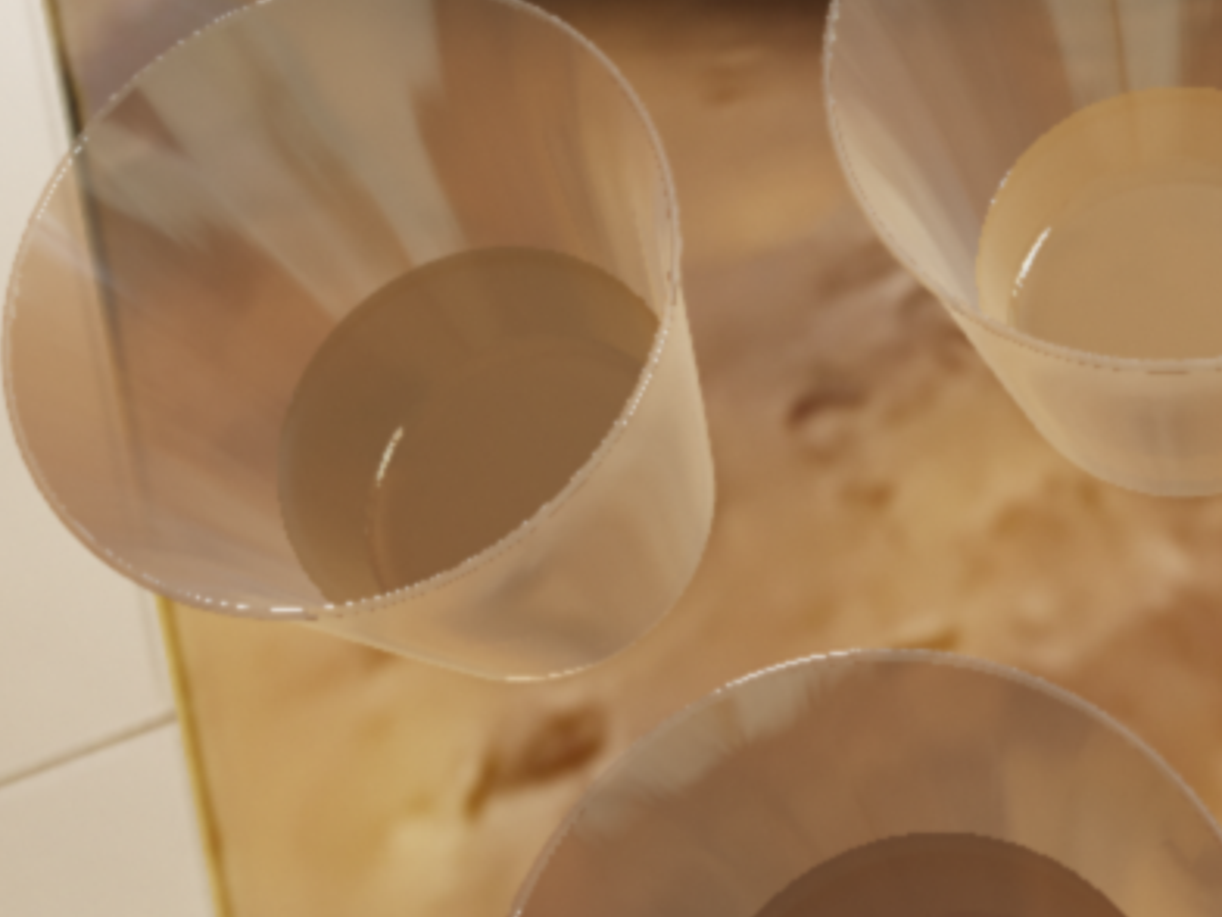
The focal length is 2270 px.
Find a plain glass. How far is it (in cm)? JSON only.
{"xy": [331, 210], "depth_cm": 29.6}
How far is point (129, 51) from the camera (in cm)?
37.0
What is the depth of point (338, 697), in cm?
31.9
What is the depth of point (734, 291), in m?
0.338
